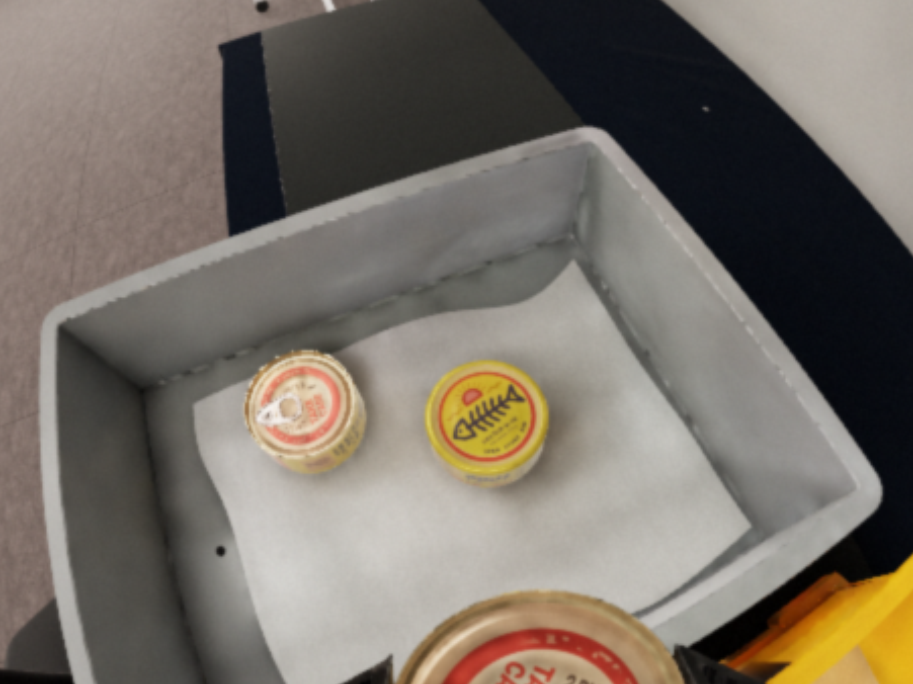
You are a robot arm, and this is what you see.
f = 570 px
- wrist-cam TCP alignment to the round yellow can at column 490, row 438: left 0.5 inches; up 1.4 inches
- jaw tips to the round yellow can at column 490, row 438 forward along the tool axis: 7.1 inches
